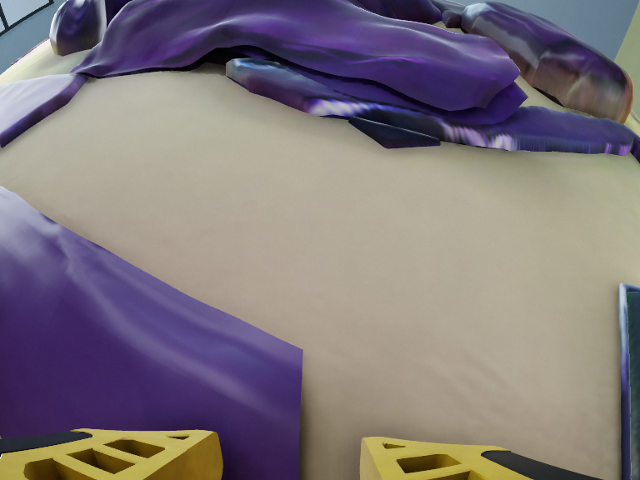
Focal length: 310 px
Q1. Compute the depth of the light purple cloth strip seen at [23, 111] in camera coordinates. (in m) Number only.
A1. 0.188

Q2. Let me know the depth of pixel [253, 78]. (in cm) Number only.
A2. 17.5

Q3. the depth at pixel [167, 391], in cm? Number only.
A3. 8.0

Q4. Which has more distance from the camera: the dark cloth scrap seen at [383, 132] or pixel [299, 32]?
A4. pixel [299, 32]

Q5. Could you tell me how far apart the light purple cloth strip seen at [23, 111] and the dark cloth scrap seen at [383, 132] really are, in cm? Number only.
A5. 34.8

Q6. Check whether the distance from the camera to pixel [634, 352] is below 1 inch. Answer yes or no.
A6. no

